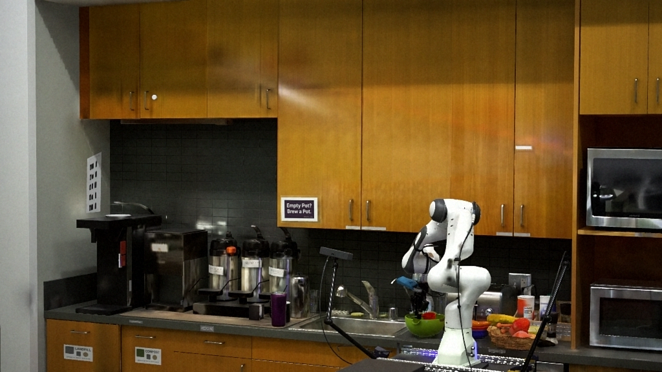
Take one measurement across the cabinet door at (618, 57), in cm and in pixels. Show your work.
Real size ≈ 28.0 cm
Endpoints: (580, 57), (648, 57)
Size in the image = 648 - 580 = 68 px
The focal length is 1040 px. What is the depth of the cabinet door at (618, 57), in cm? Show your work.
Distance from the camera = focal length * real size / size in the image = 1040 * 28.0 / 68 = 428.2 cm
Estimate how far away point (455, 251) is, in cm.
424.2
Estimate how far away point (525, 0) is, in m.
4.761
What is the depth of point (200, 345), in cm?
519.0
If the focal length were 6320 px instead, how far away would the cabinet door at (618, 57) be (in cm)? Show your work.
Distance from the camera = focal length * real size / size in the image = 6320 * 28.0 / 68 = 2602.4 cm
